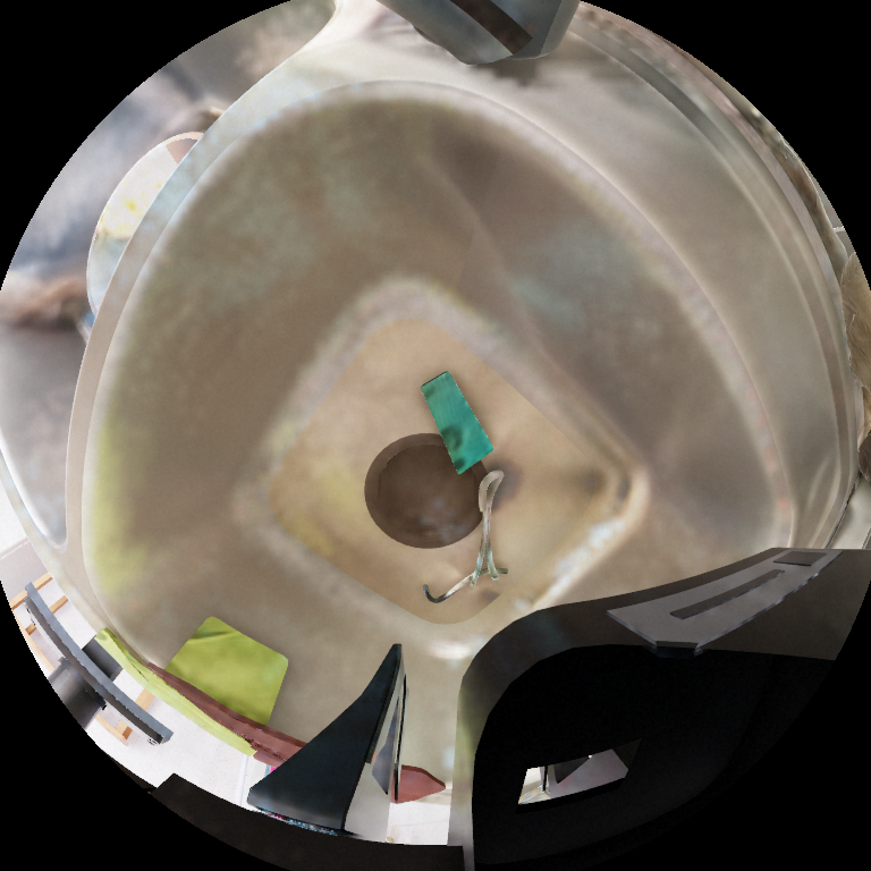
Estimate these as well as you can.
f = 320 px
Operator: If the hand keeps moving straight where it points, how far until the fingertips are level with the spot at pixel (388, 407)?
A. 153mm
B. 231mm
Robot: A
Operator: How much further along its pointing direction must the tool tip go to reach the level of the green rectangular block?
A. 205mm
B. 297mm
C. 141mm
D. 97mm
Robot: C
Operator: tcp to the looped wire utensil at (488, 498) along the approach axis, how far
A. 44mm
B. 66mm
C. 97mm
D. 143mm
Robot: D
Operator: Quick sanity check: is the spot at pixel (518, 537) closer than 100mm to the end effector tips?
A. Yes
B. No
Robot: B
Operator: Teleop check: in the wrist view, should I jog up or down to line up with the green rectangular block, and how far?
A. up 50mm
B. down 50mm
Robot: A
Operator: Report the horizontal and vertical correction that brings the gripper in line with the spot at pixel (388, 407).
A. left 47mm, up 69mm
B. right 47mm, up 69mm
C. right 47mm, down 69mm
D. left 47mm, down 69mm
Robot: A
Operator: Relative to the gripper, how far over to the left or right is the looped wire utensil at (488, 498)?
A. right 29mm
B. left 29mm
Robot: A
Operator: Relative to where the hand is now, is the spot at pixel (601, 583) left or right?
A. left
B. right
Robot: B
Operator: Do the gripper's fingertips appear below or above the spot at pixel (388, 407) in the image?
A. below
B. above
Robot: A
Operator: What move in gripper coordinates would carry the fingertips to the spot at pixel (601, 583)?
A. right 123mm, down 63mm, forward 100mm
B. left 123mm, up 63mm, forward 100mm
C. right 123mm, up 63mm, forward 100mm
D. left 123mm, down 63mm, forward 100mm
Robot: A
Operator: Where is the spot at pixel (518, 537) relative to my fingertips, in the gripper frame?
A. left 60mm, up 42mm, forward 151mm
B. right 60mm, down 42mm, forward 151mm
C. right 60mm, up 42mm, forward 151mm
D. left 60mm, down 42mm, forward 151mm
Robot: B
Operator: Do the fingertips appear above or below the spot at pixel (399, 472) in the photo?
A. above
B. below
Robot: B
